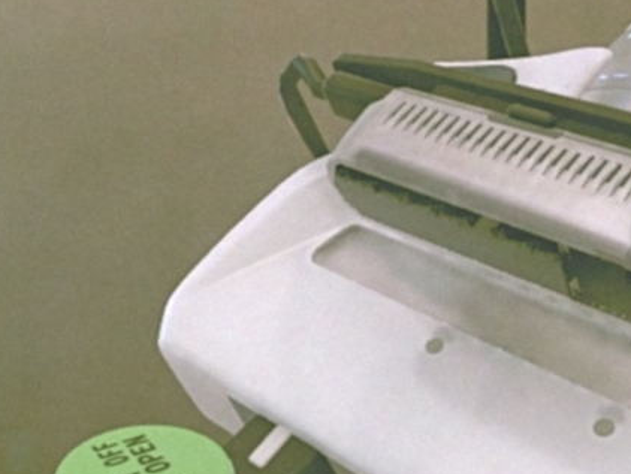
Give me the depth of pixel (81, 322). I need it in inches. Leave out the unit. 32.9
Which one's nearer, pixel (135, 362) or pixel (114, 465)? pixel (114, 465)
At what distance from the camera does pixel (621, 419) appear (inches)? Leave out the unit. 10.6
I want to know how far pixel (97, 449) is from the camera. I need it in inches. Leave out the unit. 8.8
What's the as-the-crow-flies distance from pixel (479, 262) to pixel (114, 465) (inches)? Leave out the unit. 3.5
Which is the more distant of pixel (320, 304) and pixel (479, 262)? pixel (320, 304)
